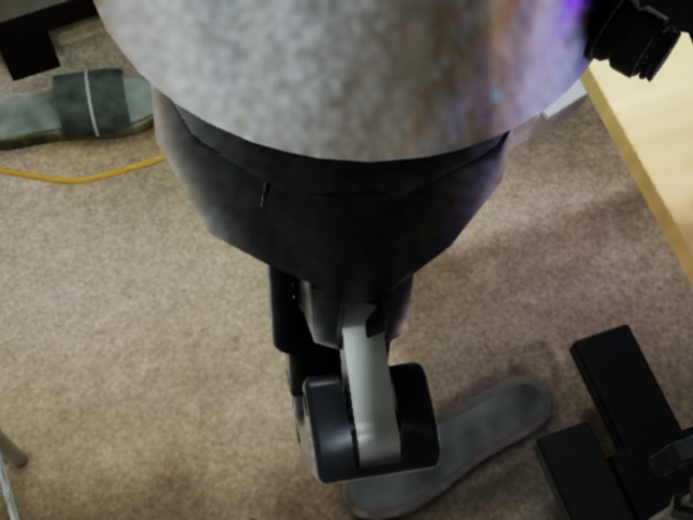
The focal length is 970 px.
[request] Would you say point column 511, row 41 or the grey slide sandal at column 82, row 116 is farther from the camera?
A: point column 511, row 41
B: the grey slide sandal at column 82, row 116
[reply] B
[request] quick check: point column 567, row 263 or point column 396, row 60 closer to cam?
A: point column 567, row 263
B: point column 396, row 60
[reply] B
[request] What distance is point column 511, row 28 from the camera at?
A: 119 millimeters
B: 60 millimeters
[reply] A
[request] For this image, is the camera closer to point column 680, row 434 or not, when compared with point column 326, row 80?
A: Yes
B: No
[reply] B
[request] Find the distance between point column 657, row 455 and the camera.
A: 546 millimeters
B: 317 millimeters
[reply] A
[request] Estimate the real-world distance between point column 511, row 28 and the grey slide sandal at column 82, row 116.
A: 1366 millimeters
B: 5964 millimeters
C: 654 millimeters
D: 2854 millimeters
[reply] A
